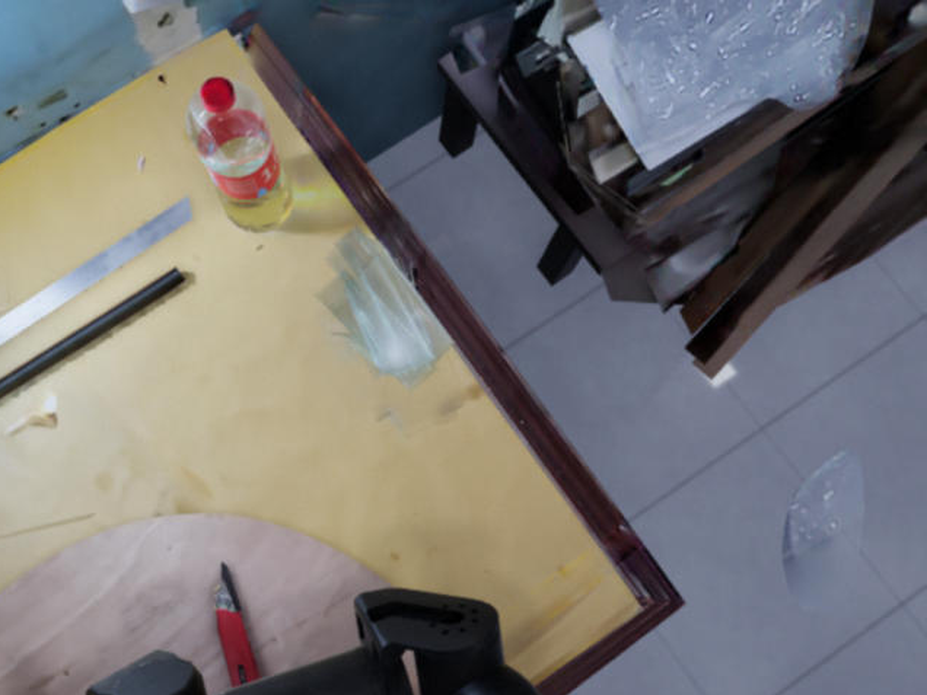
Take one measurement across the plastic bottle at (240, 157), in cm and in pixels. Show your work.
True span ≈ 7.7 cm
Opposite edges: (207, 168), (275, 146)
Span in pixels = √((275 − 207)² + (168 − 146)²) = 71 px
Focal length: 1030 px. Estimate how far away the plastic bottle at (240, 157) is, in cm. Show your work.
Depth = focal length × true span ÷ span in pixels = 1030 × 7.7 ÷ 71 = 111.7 cm
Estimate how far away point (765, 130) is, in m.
1.422
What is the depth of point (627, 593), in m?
1.168
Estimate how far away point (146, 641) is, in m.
1.156
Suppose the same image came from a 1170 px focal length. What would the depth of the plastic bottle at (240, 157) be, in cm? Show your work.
Depth = focal length × true span ÷ span in pixels = 1170 × 7.7 ÷ 71 = 126.9 cm
